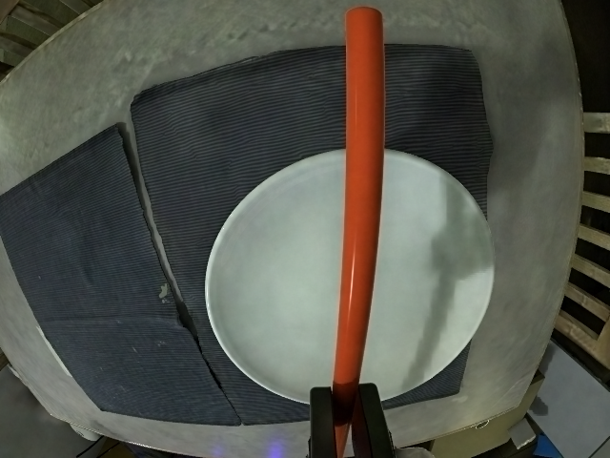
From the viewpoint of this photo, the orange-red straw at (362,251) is 61 millimetres away.
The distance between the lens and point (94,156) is 225 millimetres.
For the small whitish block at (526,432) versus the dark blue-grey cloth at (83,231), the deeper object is the small whitish block.
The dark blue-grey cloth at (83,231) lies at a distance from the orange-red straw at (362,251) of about 329 millimetres.
